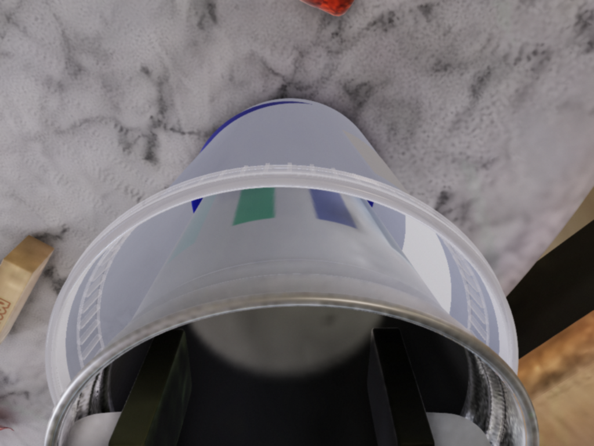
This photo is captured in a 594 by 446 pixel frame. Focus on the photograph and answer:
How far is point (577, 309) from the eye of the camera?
0.288m

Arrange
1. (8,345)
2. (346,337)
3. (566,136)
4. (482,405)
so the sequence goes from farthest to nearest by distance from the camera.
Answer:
(8,345), (566,136), (346,337), (482,405)

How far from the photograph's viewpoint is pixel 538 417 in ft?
0.814

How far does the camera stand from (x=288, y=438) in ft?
0.508

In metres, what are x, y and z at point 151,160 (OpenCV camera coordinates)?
(-0.072, -0.031, 0.238)

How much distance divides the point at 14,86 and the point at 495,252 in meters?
0.255

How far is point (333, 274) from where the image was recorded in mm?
91

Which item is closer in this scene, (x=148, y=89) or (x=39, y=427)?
(x=148, y=89)

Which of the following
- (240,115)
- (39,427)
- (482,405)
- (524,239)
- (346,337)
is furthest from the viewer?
(39,427)

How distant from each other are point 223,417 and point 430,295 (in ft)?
0.277

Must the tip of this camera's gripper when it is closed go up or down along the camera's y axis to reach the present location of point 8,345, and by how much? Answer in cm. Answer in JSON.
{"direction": "down", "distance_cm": 3.9}

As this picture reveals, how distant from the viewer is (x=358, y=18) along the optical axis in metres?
0.209

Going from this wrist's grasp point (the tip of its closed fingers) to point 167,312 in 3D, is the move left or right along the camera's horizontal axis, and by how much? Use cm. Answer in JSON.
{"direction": "left", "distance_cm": 1.8}

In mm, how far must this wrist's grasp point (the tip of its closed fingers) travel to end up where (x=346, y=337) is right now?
56

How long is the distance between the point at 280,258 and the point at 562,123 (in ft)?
0.638

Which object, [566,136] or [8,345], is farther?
[8,345]

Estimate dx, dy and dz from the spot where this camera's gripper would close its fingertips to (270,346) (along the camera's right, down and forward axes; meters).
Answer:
(-0.006, 0.013, 0.054)

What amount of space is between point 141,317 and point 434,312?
0.177ft

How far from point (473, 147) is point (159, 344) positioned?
0.592 ft

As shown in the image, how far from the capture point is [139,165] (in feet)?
0.784

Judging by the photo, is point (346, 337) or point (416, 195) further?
point (416, 195)

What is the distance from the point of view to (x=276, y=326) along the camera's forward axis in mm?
197

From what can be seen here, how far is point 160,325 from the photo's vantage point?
78mm

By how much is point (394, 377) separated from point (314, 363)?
7.5 centimetres

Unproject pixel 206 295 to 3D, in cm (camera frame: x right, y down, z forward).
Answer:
(-1.6, 1.3, 8.4)

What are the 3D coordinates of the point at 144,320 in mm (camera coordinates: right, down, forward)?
(-28, 18, 87)

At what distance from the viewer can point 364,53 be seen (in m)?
0.215
